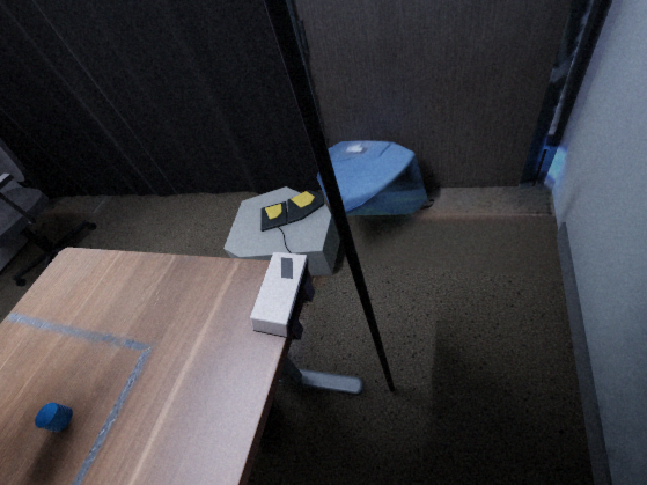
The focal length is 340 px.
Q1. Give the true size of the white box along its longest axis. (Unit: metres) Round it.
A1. 0.15 metres

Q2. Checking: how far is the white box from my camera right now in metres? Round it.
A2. 0.57 metres

